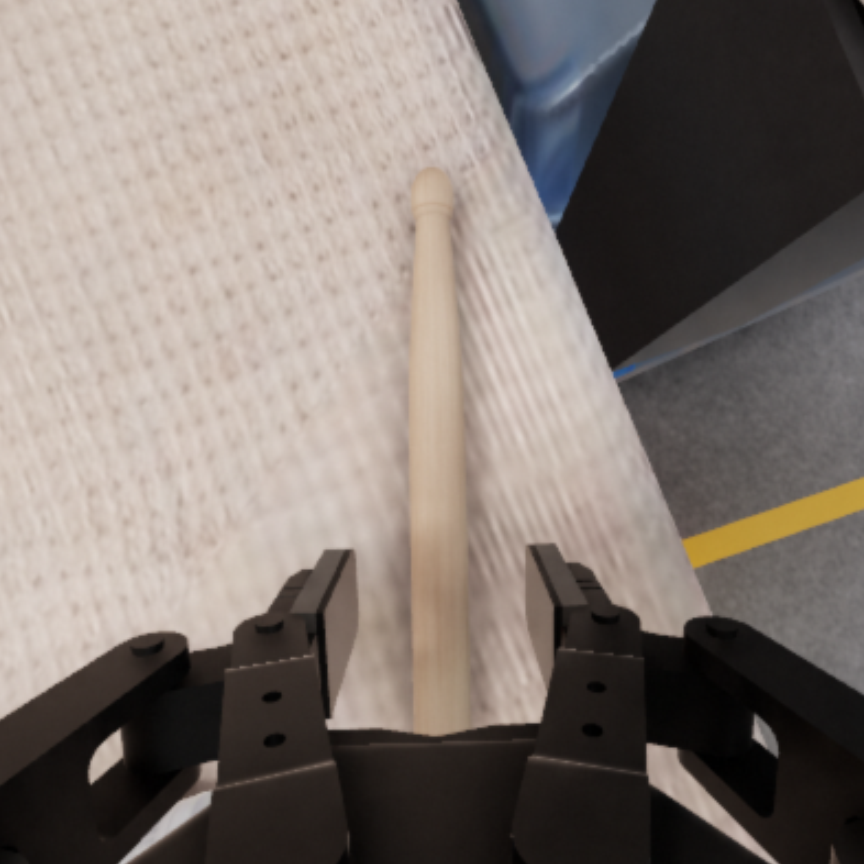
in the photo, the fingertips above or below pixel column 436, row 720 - above
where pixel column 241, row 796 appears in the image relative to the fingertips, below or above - below
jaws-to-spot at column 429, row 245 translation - left by 0.3 cm, up by 8.6 cm and forward by 5.7 cm
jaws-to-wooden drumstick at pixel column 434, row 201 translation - left by 0.2 cm, up by 9.9 cm and forward by 6.0 cm
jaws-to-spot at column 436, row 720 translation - left by 0.2 cm, down by 4.6 cm and forward by 1.8 cm
